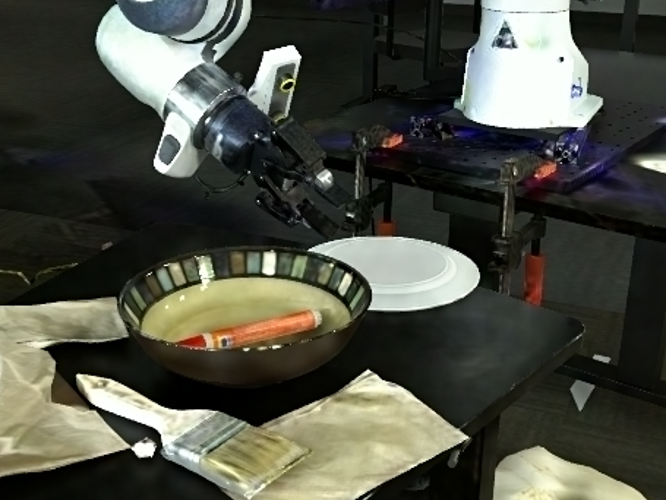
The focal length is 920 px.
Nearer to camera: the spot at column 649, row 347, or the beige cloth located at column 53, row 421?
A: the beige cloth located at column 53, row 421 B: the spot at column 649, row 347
A
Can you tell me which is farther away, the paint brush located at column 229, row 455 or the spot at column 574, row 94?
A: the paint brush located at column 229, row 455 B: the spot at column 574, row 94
B
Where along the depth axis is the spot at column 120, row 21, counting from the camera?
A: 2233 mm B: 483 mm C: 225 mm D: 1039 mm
D
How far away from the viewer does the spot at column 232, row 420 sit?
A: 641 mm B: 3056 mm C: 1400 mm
A
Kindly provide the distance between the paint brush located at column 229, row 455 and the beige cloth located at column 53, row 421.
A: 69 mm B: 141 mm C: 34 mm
B
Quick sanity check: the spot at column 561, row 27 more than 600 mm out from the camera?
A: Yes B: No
A
